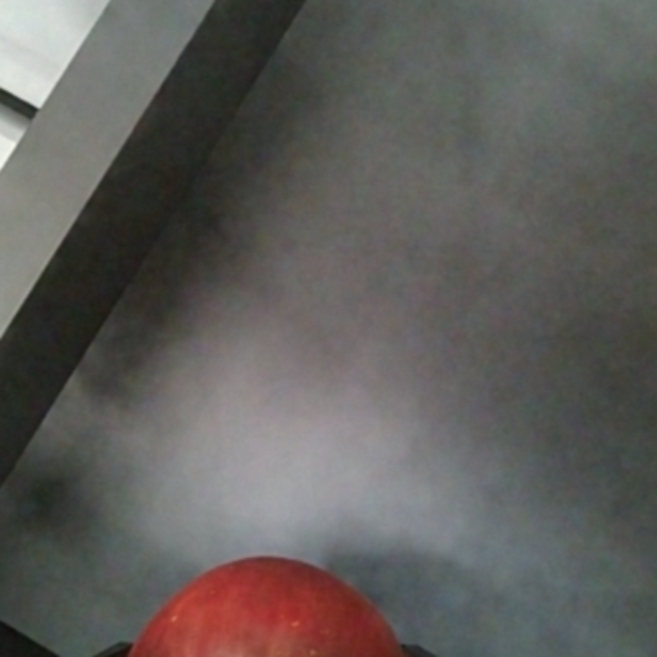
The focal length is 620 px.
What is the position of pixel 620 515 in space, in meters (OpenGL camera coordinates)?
(0.109, -0.070, -0.235)

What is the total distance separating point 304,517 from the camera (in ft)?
0.75

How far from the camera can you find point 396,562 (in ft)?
0.75

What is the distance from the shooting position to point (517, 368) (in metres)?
0.24

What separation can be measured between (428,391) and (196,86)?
0.13 metres

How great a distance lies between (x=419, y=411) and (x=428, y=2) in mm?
156

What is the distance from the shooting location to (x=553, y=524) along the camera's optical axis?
233mm

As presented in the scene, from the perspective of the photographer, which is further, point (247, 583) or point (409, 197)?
point (409, 197)

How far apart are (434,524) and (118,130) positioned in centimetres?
17.1

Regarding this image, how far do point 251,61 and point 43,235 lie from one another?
0.338ft

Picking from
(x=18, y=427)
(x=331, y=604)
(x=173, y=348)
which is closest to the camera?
(x=331, y=604)

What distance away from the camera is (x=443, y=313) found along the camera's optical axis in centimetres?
23.7

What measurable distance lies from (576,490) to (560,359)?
49 mm

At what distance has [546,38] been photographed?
0.806 feet

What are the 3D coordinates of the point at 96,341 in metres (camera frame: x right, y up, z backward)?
(-0.086, -0.005, -0.230)

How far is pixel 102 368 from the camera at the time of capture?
9.04 inches

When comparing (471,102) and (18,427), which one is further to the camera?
(471,102)

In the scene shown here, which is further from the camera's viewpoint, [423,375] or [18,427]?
[423,375]

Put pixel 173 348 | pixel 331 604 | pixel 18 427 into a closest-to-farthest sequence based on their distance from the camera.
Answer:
1. pixel 331 604
2. pixel 18 427
3. pixel 173 348

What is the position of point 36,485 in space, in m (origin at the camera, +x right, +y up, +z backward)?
(-0.107, -0.058, -0.226)

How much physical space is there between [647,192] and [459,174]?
73 millimetres

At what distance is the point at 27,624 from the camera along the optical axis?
0.22m

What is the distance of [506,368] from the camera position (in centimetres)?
23.6
